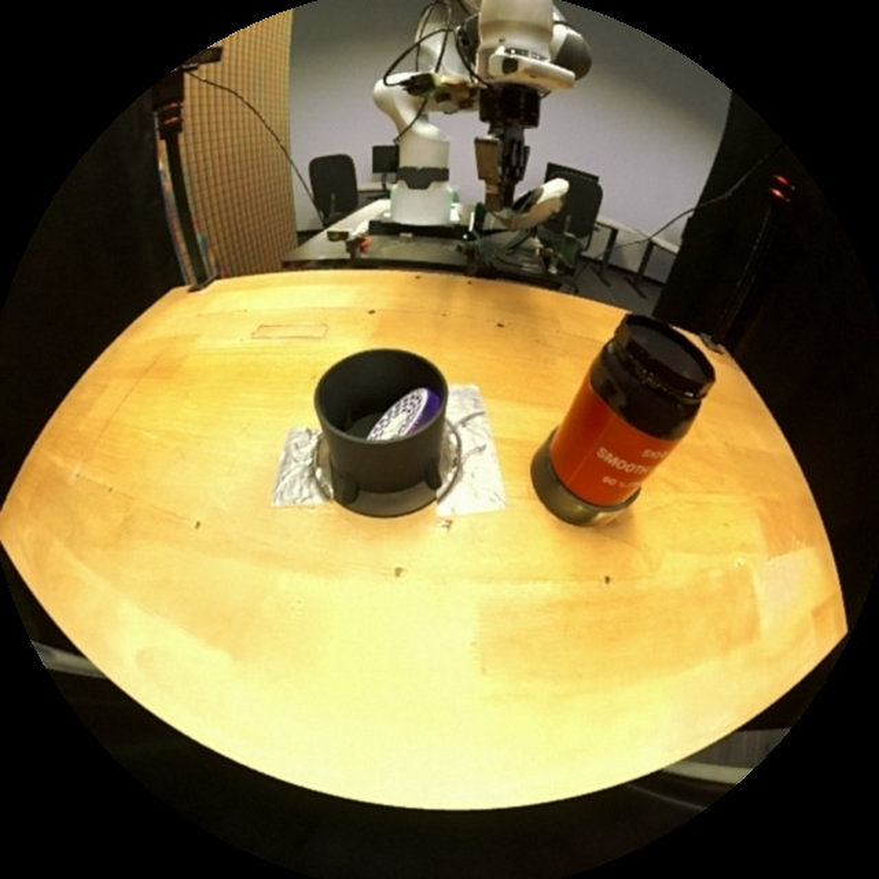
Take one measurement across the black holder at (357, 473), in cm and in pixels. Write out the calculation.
Actual size: about 11.3 cm
Edges: (371, 517), (384, 347)
Size in the image = sqrt((384 - 371)^2 + (517 - 347)^2) = 170 px
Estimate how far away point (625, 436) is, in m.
0.139
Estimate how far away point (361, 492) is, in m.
0.199
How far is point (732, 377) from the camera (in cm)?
37.9
